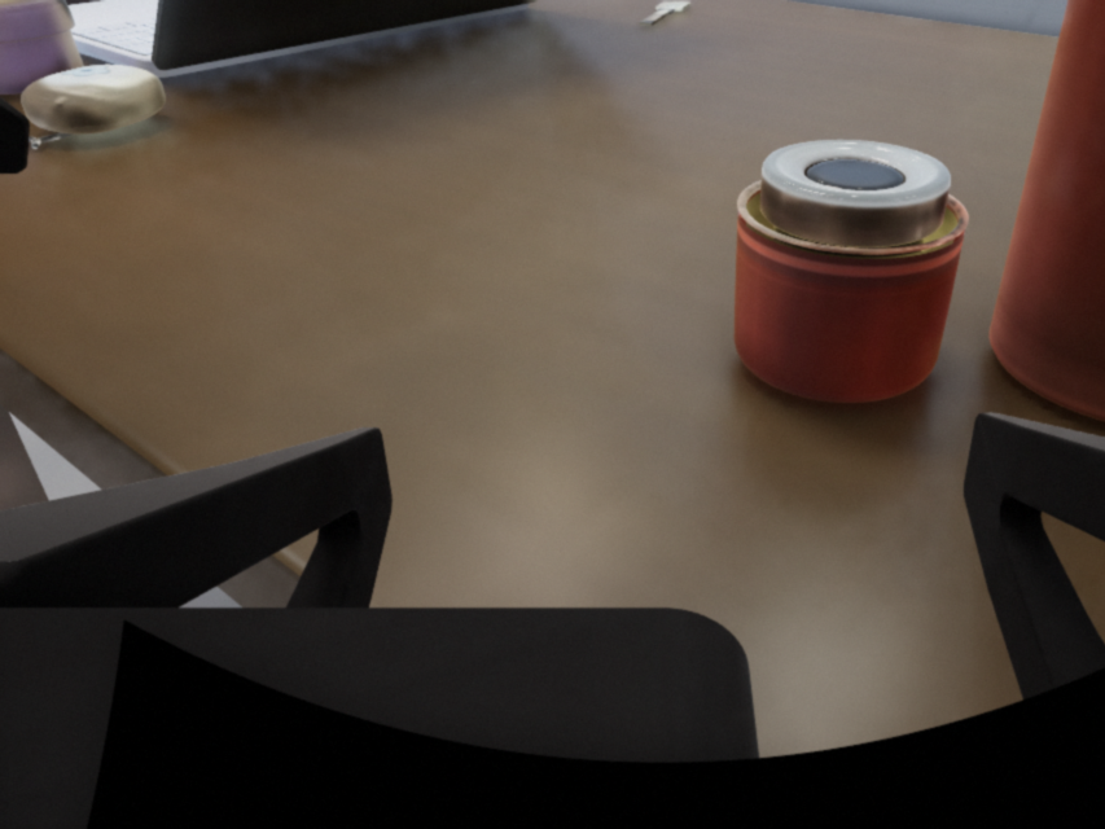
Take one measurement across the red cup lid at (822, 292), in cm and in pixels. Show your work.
Real size ≈ 6.0 cm
Endpoints: (734, 286), (950, 303)
Apparent size = √((950 - 734)² + (303 - 286)²) = 217 px
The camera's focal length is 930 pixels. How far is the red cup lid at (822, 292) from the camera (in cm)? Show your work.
Depth = focal length × real size / apparent size = 930 × 6.0 / 217 = 25.7 cm
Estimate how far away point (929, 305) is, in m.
0.25
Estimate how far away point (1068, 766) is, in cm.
1.7
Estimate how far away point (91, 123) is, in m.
0.46
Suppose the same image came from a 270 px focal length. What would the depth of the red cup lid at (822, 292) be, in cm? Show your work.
Depth = focal length × real size / apparent size = 270 × 6.0 / 217 = 7.5 cm
